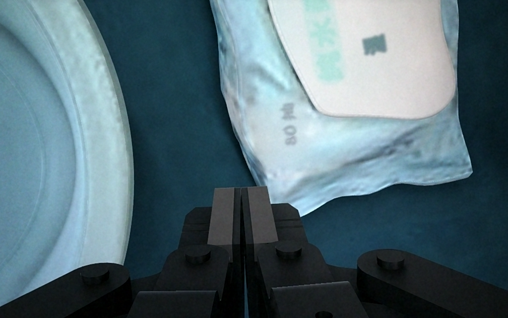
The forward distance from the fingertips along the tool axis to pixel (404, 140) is 13 cm.
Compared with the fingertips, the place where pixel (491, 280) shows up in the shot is lower.
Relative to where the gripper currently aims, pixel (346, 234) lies 6 cm to the right and 7 cm down.
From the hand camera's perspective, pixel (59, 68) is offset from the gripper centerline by 3 cm up.
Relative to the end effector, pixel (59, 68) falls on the left.
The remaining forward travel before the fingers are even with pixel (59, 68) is 9 cm.
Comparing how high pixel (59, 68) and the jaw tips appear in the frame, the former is higher.
